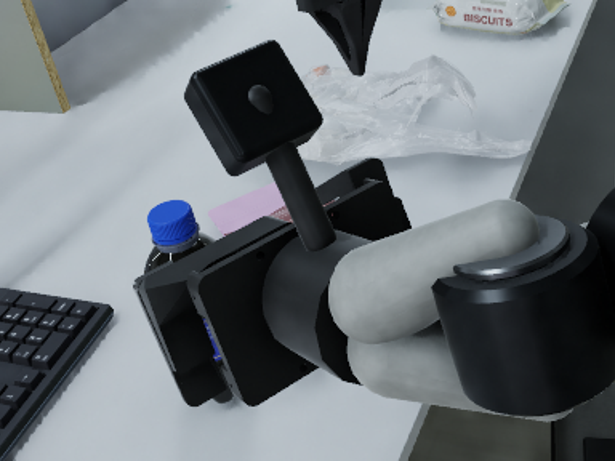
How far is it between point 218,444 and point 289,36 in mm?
745

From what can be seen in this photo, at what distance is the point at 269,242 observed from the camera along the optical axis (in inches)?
13.96

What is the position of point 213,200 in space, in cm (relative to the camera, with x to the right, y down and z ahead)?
(-9.6, -3.0, 85.7)

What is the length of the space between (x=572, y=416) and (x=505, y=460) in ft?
0.73

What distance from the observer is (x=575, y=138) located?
1.57m

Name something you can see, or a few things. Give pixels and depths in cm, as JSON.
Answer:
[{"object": "white plastic bag", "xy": [375, 108], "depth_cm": 87.7}]

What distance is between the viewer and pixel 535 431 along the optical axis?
1.48m

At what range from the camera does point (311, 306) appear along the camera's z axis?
0.32 metres

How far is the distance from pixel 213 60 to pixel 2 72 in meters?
0.28

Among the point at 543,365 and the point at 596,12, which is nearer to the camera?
the point at 543,365

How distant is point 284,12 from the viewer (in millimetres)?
1279

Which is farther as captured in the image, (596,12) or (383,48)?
(596,12)

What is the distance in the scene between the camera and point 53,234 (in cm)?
85.8

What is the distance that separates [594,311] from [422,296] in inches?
2.23

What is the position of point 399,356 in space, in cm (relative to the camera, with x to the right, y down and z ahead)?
(3.4, 4.6, 31.0)

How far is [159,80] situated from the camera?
1145mm

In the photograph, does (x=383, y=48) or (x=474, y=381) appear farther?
(x=383, y=48)

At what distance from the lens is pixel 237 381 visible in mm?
357
